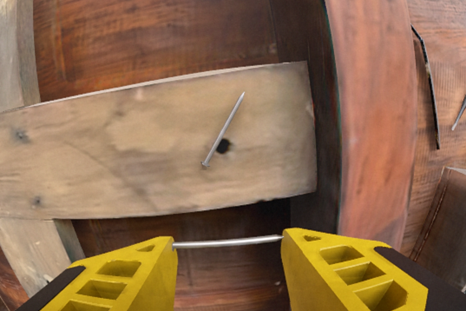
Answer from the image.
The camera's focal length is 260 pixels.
alignment offset from the gripper axis to the wooden cross brace near (92,164) (cm; count right and up as positive): -8, 0
distance from camera to the wooden cross brace near (92,164) (cm): 14
